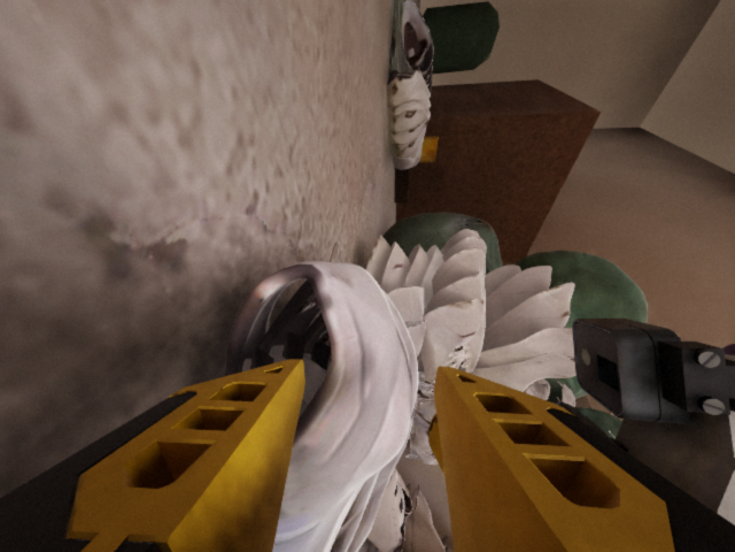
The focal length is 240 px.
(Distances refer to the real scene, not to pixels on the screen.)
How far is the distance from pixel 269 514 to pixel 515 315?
1.657 ft

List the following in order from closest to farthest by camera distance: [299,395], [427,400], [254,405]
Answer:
[254,405] < [299,395] < [427,400]

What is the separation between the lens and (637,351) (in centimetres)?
10.7

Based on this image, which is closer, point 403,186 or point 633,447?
point 633,447

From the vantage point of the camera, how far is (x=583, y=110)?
1030mm

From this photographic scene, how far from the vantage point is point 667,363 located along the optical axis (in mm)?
101

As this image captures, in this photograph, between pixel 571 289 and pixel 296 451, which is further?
pixel 571 289

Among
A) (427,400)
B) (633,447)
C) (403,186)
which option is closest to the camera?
(633,447)

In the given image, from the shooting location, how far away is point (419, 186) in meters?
1.366

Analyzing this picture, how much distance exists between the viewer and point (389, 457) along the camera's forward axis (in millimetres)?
136

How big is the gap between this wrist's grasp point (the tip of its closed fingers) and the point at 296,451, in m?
0.046

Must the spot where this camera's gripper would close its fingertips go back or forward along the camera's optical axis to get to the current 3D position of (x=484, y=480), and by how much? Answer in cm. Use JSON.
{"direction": "back", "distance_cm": 4.2}

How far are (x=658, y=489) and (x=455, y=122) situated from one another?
1363mm

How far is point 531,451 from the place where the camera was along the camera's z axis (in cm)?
4.6

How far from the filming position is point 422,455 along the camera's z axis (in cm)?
76.1

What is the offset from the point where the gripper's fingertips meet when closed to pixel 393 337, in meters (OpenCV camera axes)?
(0.014, -0.001, 0.045)

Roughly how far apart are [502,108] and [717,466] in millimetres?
1459

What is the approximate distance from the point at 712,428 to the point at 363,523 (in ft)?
0.835

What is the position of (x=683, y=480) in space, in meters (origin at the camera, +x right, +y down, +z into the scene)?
(0.135, 0.087, 0.103)

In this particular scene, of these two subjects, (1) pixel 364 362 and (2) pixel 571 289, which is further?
(2) pixel 571 289

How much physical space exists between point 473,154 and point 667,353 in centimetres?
133.5

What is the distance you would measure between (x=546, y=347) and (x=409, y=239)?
0.428m

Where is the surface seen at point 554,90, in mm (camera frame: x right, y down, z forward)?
(1037, -1030, 1340)

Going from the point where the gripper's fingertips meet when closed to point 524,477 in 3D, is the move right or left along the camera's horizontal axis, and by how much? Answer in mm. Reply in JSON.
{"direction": "right", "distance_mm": 25}

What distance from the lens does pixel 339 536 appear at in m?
0.202

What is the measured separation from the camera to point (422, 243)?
2.292ft

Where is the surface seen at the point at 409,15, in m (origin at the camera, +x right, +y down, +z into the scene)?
(0.168, -1.044, 0.969)
